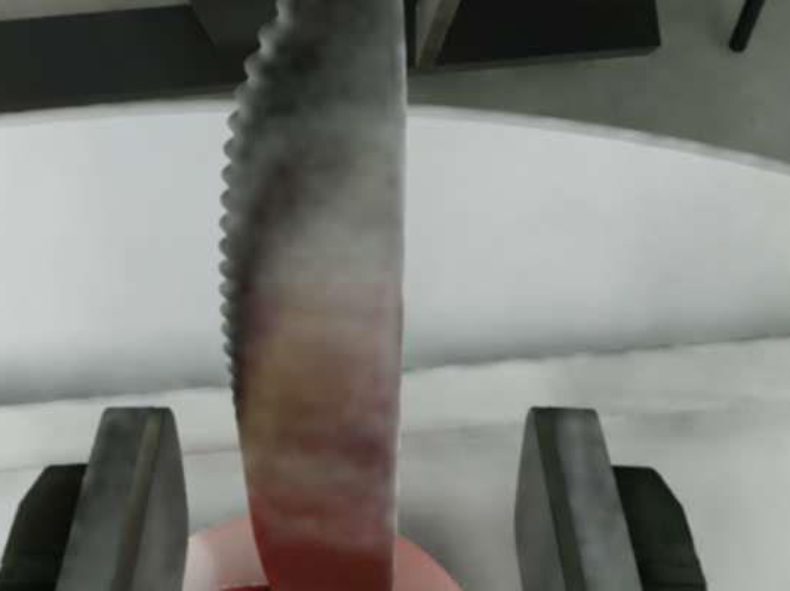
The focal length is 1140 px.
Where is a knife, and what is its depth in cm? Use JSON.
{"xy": [300, 295], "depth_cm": 10.2}
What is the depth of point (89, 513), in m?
0.104
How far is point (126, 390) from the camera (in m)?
0.236
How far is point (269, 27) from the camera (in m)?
0.081
